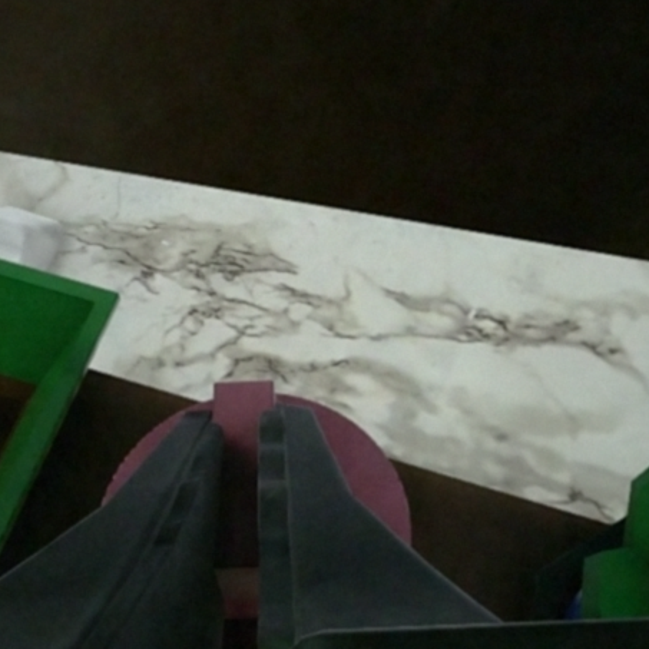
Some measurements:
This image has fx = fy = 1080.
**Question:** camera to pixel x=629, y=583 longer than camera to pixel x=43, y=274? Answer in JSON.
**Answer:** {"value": false}

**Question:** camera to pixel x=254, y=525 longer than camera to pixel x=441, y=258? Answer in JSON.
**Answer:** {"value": false}

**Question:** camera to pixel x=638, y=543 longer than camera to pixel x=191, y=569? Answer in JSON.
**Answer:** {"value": true}

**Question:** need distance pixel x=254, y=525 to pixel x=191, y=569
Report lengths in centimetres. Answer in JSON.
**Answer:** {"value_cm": 2.0}

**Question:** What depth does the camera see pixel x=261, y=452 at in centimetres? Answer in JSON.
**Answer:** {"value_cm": 12.4}

